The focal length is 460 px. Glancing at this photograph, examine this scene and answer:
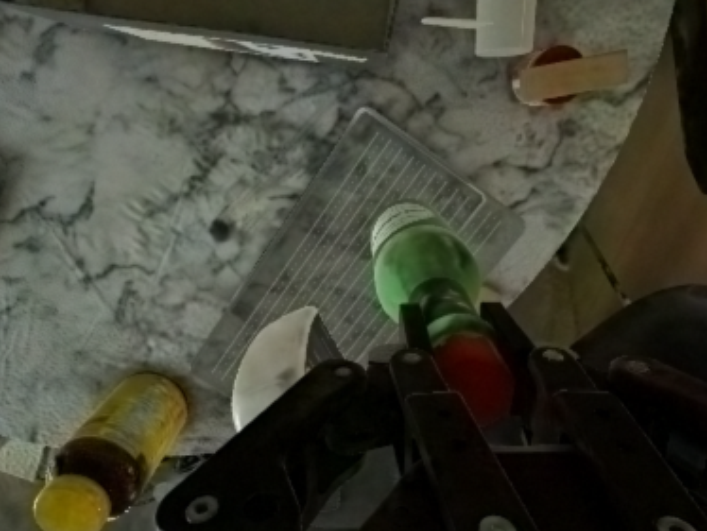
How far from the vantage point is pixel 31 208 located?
455 millimetres

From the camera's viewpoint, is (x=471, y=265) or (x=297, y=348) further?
(x=297, y=348)

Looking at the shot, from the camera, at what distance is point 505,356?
0.138 m

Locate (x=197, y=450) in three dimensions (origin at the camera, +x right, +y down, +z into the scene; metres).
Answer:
(-0.180, 0.213, 0.536)

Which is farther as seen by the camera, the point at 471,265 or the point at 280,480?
the point at 471,265

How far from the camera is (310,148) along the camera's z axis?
1.416 ft

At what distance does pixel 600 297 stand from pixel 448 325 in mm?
1284

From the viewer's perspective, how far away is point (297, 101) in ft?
1.375

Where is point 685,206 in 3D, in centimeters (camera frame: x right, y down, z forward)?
(84.6, -15.1, 117.7)

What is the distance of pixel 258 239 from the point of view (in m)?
0.459

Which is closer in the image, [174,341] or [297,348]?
[297,348]

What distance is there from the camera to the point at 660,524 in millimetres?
68

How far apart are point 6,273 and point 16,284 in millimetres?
15

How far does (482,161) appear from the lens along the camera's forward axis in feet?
1.415

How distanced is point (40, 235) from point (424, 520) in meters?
0.513

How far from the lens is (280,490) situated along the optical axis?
7.9 cm

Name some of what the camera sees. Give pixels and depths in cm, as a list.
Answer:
- yellow capped brown jar (131, 445): 40.6 cm
- wooden block (586, 67): 34.2 cm
- green bottle (409, 233): 21.2 cm

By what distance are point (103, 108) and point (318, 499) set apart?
44.0 centimetres
